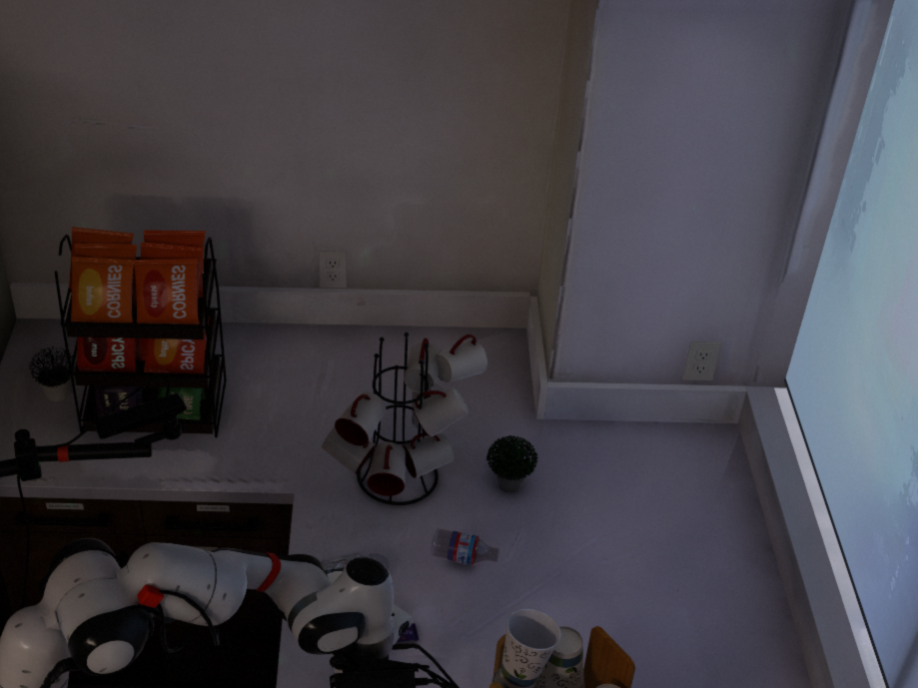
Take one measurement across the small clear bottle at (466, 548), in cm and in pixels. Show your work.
True size ≈ 14.4 cm
Opposite edges: (431, 541), (498, 555)
Size in the image = sqrt((498 - 431)^2 + (555 - 541)^2) = 68 px
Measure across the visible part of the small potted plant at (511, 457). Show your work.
True size ≈ 11.0 cm
Opposite edges: (496, 478), (525, 440)
Size in the image = sqrt((525 - 496)^2 + (478 - 440)^2) = 48 px
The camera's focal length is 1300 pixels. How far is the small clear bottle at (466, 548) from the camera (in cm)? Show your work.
Distance from the camera = focal length * true size / size in the image = 1300 * 14.4 / 68 = 275.3 cm
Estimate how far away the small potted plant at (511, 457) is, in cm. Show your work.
Distance from the camera = focal length * true size / size in the image = 1300 * 11.0 / 48 = 297.9 cm
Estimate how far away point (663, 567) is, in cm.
278.6
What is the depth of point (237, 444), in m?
3.088
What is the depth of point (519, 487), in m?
2.959
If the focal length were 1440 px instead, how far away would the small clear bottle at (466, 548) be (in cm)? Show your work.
Distance from the camera = focal length * true size / size in the image = 1440 * 14.4 / 68 = 304.9 cm
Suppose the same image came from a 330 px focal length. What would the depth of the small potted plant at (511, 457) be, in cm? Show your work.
Distance from the camera = focal length * true size / size in the image = 330 * 11.0 / 48 = 75.6 cm
